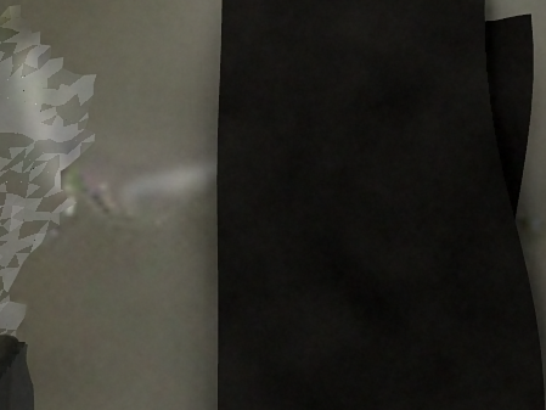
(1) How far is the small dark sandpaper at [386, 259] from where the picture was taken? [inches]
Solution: around 6.6 in
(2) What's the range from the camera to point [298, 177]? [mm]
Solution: around 169 mm
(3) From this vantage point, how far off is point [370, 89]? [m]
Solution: around 0.172 m
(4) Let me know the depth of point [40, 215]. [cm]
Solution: around 17.7 cm
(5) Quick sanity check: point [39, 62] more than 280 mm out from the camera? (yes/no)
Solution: no
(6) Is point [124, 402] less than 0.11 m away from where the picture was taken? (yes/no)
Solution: no
